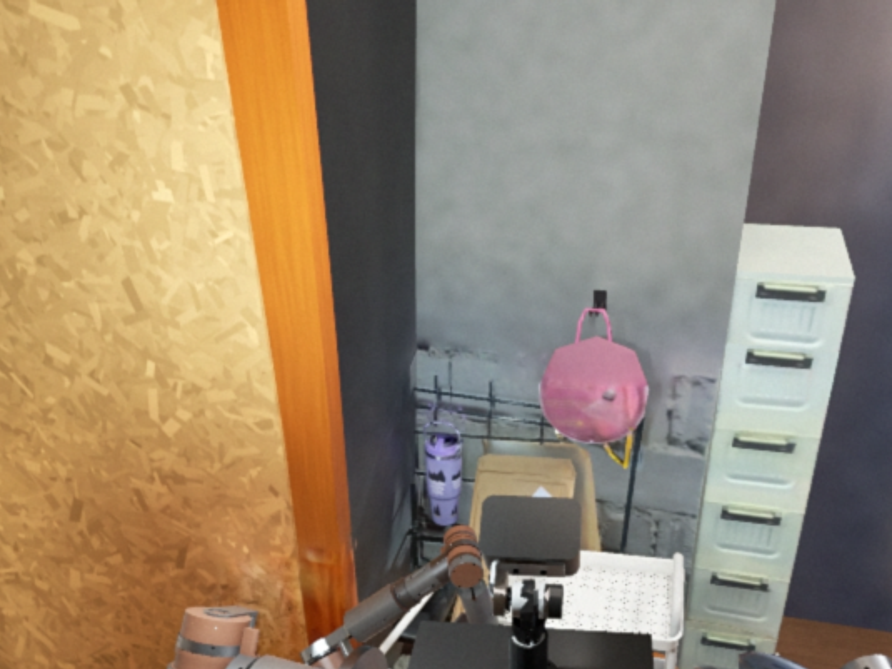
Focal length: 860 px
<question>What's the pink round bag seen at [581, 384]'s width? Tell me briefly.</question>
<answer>0.23 m, roughly.</answer>
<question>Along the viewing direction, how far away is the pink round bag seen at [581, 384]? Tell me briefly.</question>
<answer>It's 1.87 m away.</answer>
